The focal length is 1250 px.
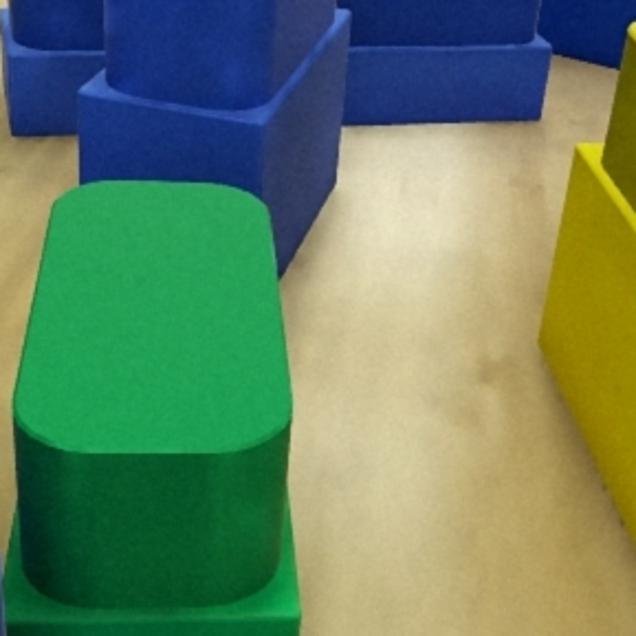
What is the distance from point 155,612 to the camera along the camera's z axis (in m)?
0.130

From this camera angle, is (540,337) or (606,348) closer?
(606,348)

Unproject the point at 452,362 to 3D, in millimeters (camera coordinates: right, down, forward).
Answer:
(23, 7, 211)

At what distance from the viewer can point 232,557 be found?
129 mm

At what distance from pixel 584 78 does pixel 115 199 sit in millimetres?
205

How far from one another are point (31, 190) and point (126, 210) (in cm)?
9.8

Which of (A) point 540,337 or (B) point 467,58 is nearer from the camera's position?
(A) point 540,337

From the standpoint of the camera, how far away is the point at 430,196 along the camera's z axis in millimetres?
266

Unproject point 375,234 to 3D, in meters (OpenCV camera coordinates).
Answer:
(0.011, -0.017, 0.250)

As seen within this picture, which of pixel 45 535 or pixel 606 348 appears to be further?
pixel 606 348

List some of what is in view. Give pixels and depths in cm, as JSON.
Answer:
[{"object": "small green block", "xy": [199, 593], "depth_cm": 13.1}]

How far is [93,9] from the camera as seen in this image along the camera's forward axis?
0.873 ft

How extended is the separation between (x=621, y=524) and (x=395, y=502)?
0.107 ft

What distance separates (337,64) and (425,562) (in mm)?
112

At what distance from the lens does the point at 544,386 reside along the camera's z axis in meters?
0.207

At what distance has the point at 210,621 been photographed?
131 millimetres

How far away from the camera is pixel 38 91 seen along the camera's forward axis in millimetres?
271

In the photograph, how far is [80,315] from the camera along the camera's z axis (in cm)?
14.0
